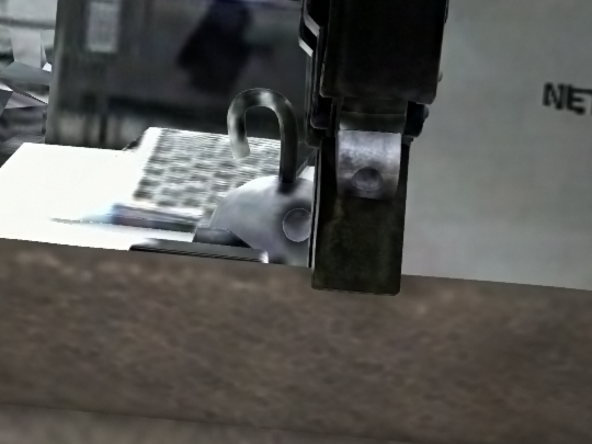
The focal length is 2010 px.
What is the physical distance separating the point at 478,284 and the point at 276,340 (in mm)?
55

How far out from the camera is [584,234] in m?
1.181

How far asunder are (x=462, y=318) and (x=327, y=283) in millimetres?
39

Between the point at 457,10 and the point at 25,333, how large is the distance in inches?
26.35

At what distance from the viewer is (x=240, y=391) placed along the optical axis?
53.5 centimetres

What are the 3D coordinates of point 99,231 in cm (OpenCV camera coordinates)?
(-15.3, 0.8, 155.3)

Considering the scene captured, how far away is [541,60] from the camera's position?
115.7 cm

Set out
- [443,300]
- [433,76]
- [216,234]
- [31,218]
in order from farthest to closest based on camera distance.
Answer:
[31,218] > [216,234] > [443,300] > [433,76]

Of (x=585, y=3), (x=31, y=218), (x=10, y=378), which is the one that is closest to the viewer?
(x=10, y=378)

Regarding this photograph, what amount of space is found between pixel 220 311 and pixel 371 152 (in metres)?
0.061

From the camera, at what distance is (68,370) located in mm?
532

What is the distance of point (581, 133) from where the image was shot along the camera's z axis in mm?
1166

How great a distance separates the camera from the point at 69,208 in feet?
5.215

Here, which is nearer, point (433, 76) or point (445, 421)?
point (433, 76)

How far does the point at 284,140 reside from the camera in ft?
4.707

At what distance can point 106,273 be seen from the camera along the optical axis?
500 mm

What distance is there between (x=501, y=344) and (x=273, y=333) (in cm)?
5.8

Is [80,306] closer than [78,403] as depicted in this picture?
Yes

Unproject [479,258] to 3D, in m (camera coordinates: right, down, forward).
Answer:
(0.108, 0.021, 1.188)

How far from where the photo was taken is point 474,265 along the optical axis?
1190 millimetres

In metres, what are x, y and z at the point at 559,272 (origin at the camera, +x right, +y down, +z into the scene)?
(0.154, 0.029, 1.188)

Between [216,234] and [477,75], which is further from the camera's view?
[216,234]

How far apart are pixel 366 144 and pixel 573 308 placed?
6.9cm
